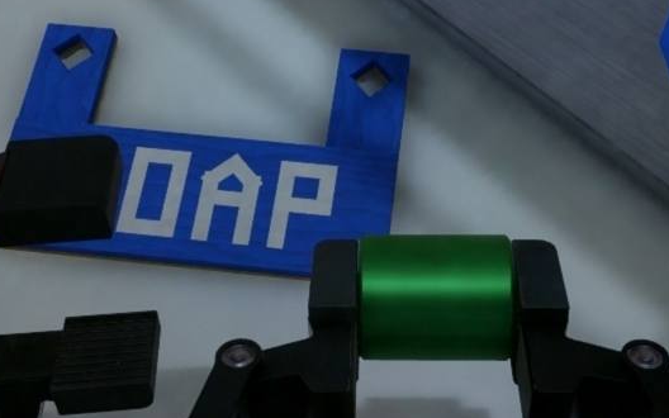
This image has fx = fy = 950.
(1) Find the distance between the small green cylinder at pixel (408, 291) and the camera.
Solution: Estimated at 0.161 m.
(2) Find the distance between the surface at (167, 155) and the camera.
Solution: Estimated at 0.311 m.
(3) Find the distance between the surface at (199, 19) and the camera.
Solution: Estimated at 0.343 m.
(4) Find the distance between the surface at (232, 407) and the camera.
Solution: Estimated at 0.140 m.
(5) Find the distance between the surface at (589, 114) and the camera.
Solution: Estimated at 0.305 m.
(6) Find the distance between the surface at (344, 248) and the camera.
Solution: Estimated at 0.169 m.
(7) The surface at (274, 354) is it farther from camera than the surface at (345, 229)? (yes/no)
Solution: No
